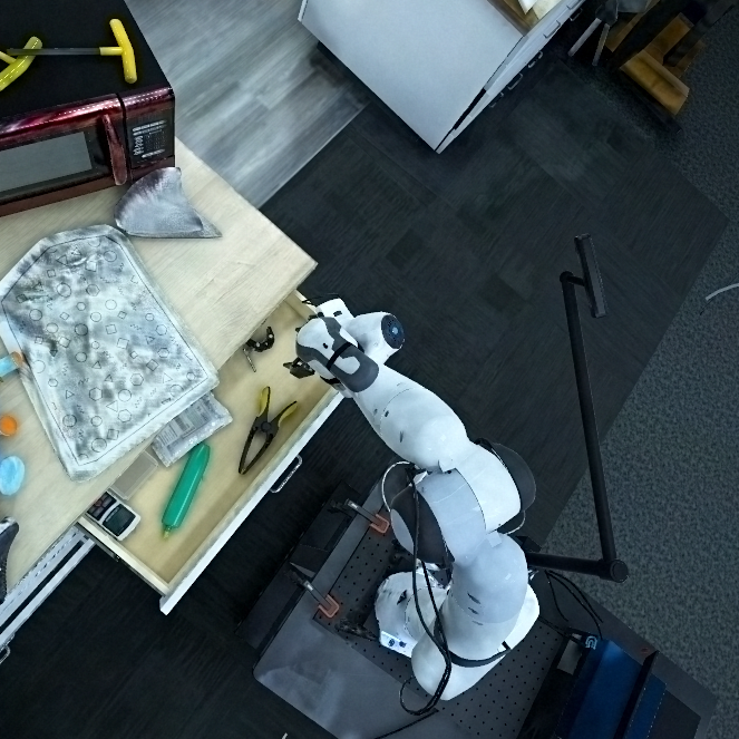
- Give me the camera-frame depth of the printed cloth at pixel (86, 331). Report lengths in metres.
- About 1.24 m
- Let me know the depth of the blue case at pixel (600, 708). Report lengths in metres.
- About 1.34 m
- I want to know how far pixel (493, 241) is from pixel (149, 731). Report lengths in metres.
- About 2.23 m
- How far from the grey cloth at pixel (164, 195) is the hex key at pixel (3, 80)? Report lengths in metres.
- About 0.38 m
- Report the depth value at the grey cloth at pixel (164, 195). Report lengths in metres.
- About 1.32 m
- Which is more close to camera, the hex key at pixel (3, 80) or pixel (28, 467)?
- The hex key at pixel (3, 80)
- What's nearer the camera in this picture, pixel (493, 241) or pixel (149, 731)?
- Pixel (149, 731)
